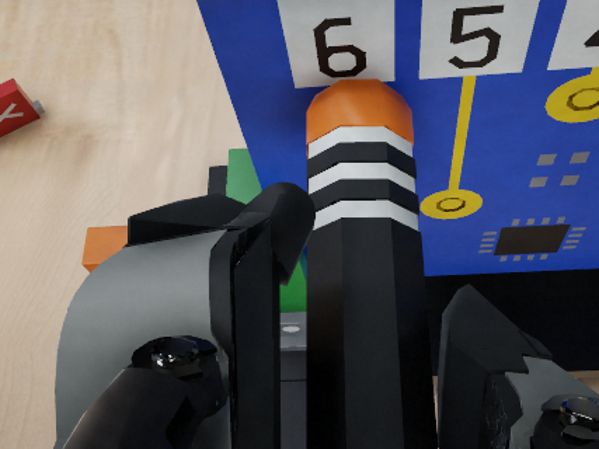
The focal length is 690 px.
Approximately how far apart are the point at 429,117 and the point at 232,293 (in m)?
0.08

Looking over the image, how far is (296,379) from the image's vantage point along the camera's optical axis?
249 millimetres

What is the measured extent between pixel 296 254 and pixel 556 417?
0.145 feet

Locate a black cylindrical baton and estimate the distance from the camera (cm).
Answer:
(375, 195), 12.9 cm

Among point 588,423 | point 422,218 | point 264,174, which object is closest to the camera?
point 588,423

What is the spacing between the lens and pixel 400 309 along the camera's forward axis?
0.12 meters

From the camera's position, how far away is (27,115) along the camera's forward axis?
0.33 meters

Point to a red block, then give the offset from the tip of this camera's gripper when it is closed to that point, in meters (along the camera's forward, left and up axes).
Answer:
(9, 107), offset (0.190, 0.146, 0.074)

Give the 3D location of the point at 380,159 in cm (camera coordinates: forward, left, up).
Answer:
(13.2, -1.6, 1.2)

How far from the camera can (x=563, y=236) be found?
0.21 metres

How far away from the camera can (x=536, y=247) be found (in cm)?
21.7

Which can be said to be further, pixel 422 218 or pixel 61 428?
pixel 422 218

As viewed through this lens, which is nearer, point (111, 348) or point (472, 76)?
point (111, 348)

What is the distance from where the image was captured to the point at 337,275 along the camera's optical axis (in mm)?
123

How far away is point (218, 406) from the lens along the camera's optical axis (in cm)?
7.3

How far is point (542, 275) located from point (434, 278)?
0.04 m

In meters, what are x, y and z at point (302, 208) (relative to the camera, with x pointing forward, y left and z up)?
(0.103, 0.000, 0.002)

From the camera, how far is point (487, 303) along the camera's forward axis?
0.390 ft
